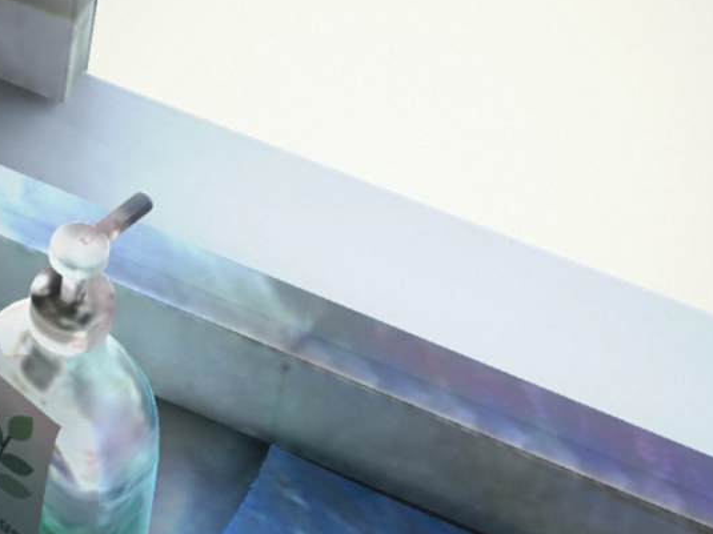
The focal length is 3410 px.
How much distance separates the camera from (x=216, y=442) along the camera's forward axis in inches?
45.78

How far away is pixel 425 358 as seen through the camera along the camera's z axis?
1132mm

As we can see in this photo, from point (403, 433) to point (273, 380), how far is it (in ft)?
0.154

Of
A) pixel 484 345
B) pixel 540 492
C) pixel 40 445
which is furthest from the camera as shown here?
pixel 484 345

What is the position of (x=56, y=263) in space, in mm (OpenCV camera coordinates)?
(-89, -1, 1011)

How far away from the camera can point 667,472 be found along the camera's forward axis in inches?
44.10

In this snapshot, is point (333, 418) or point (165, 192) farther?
point (165, 192)

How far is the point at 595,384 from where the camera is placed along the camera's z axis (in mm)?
1203

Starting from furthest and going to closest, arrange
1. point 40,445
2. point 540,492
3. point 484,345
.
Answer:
point 484,345 → point 540,492 → point 40,445

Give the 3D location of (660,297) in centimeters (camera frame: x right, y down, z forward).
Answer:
(11.0, 1.1, 123.1)

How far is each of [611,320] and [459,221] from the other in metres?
0.067

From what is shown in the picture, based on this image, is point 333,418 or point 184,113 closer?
point 333,418

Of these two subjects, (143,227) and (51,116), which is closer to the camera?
(143,227)

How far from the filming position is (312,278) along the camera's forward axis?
121.1 cm

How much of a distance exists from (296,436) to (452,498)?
0.187ft

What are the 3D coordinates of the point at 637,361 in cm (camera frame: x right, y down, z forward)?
(10.0, 3.4, 121.2)

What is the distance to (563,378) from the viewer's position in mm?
1202

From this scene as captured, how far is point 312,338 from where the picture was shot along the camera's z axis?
1.130m

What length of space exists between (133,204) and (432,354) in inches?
5.90

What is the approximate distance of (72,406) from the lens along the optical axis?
104.6cm

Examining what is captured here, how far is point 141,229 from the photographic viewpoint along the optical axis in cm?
114.6

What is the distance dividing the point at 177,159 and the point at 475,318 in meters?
0.123

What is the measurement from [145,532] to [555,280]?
20.0cm
